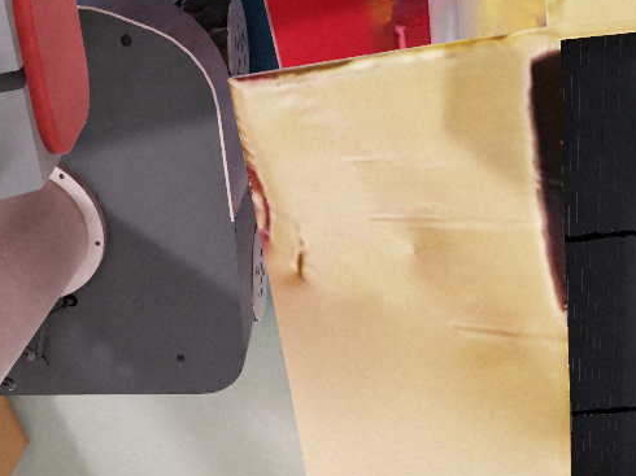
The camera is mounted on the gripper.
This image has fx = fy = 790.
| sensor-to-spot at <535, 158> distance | 274 millimeters. |
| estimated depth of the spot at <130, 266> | 949 millimeters. |
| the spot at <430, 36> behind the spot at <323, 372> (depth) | 199 millimeters. |
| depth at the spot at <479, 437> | 352 millimeters. |
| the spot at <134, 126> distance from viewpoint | 869 millimeters. |
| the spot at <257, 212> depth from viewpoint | 359 millimeters. |
